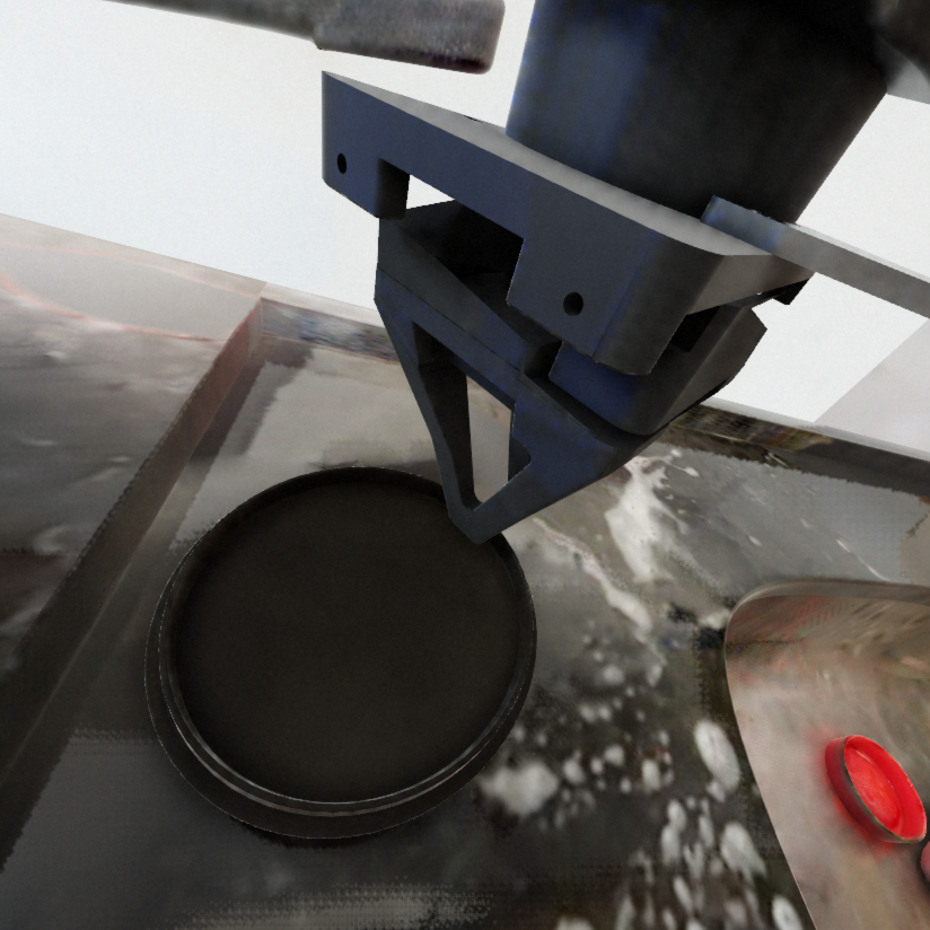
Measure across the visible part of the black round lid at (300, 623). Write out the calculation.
Real span ≈ 9.4 cm
Edges: (198, 540), (481, 769)
Apparent span = √((481 − 198)² + (769 − 540)²) = 364 px
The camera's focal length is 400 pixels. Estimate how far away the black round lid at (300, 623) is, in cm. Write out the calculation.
Distance from the camera = focal length × real span / apparent span = 400 × 9.4 / 364 = 10.3 cm
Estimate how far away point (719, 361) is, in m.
0.08
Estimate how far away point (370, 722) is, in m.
0.10
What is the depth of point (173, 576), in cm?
10.4
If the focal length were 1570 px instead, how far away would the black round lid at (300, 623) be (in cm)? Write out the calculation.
Distance from the camera = focal length × real span / apparent span = 1570 × 9.4 / 364 = 40.5 cm
